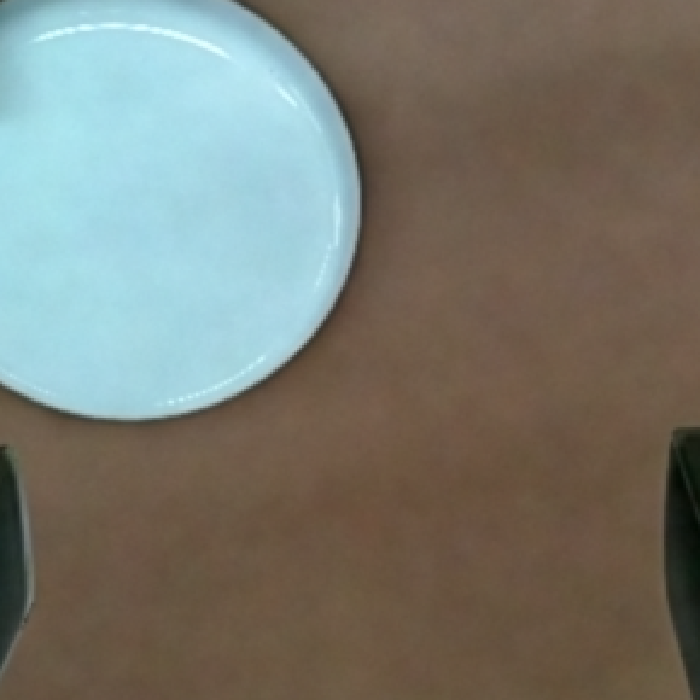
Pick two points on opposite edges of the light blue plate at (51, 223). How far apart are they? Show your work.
Actual size ≈ 17.6 cm
Edge pixels: (24, 395), (233, 2)
Apparent size = √((233 − 24)² + (395 − 2)²) = 445 px
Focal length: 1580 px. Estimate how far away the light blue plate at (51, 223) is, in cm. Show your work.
Distance = focal length × actual size ÷ apparent size = 1580 × 17.6 ÷ 445 = 62.5 cm
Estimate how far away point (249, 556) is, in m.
0.673
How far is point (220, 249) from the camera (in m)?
0.607
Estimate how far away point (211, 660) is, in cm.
68.8
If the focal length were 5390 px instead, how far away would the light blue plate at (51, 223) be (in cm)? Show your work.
Distance = focal length × actual size ÷ apparent size = 5390 × 17.6 ÷ 445 = 213.2 cm
